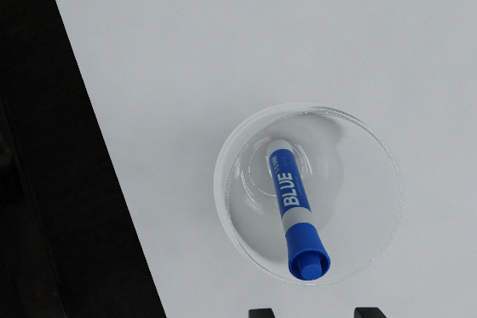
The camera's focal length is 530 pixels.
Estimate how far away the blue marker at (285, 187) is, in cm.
30.3
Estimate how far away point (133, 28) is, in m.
0.343
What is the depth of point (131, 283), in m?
1.021
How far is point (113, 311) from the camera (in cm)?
102.9
